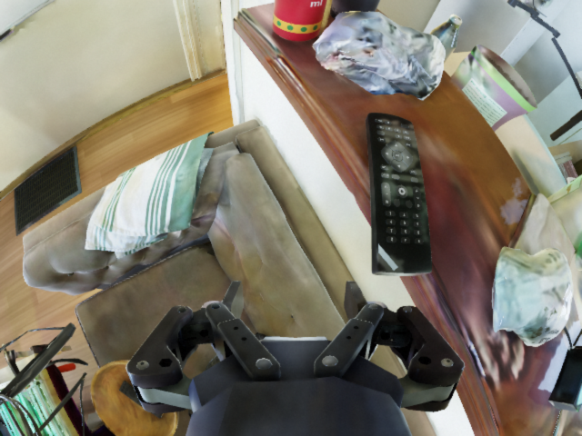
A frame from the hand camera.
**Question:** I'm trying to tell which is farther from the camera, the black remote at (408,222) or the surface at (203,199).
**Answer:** surface at (203,199)

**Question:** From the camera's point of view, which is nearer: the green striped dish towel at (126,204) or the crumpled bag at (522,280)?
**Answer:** crumpled bag

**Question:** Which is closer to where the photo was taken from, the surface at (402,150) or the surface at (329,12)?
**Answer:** surface at (402,150)

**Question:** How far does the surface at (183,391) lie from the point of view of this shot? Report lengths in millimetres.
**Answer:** 86

